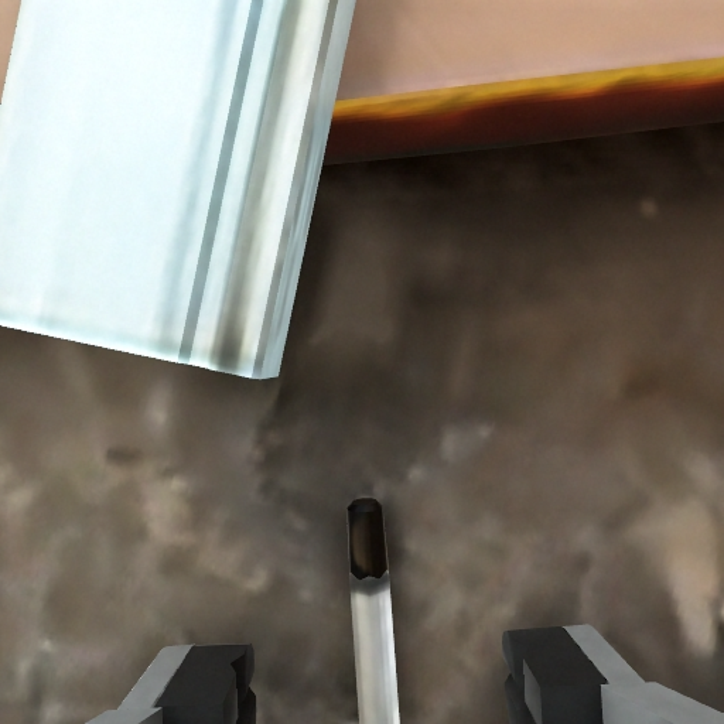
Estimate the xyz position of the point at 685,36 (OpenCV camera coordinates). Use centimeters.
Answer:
(4.3, -4.4, 6.0)

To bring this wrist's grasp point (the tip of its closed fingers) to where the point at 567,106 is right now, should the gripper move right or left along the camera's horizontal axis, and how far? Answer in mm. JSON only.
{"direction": "right", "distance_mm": 29}

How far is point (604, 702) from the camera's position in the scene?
6.1 centimetres

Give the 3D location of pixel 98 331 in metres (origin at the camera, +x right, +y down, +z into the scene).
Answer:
(-0.030, -0.003, 0.052)

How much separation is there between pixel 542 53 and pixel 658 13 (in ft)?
0.053

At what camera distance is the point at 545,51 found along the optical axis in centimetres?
6.1

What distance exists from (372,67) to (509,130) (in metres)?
0.028

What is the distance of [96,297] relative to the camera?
0.169 feet

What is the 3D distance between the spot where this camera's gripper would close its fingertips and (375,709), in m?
0.006

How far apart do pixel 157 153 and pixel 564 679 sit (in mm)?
86

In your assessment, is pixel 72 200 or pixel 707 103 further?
pixel 707 103

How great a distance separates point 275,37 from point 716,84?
6.4cm

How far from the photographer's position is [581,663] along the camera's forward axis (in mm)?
66

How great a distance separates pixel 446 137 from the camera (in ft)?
0.256

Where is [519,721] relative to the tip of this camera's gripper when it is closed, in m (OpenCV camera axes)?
(0.022, 0.002, -0.008)

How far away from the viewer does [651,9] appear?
61 mm

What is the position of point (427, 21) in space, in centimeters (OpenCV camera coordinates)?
(0.9, -4.7, 6.2)

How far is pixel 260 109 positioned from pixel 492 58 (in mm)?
34

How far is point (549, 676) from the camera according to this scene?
6.4cm

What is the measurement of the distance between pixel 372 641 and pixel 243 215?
0.242 feet

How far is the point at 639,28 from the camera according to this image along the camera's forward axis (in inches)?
2.39

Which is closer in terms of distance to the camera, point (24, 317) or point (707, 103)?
point (24, 317)

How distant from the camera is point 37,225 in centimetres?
5.2
